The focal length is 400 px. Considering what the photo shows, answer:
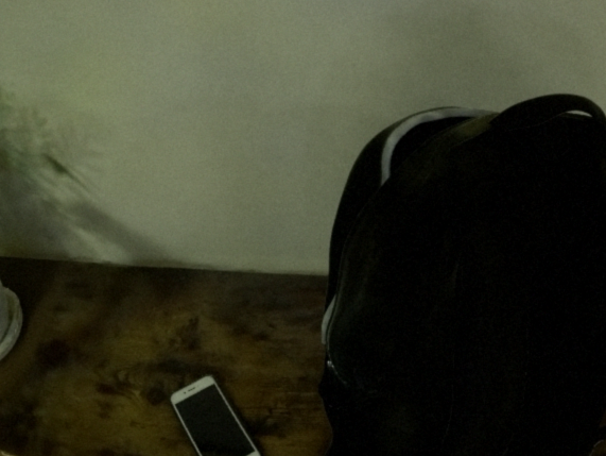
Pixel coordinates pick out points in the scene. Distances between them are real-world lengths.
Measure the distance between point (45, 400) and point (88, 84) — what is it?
434mm

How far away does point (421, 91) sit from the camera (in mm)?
412

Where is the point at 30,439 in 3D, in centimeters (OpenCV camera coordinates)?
(-38.3, 28.4, 40.4)

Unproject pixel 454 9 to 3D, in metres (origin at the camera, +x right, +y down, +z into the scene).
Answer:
(0.150, -0.223, 0.339)

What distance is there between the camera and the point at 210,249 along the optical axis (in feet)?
2.038

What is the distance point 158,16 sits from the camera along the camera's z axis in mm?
361

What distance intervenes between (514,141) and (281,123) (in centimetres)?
28.9

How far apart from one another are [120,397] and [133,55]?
1.411 feet

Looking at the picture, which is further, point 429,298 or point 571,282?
point 571,282

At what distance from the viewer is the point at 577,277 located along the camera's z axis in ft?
1.039

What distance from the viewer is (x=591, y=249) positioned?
0.984 ft

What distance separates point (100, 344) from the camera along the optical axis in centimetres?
51.8

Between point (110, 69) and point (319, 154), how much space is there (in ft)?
0.901

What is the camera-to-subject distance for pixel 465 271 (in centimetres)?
22.9

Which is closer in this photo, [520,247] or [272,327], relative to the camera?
[520,247]

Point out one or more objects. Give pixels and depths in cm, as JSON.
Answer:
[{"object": "white smartphone", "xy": [209, 410], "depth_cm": 44.9}, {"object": "black backpack", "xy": [546, 266], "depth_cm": 31.1}]

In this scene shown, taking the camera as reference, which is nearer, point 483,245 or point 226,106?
point 483,245

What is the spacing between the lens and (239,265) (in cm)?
64.6
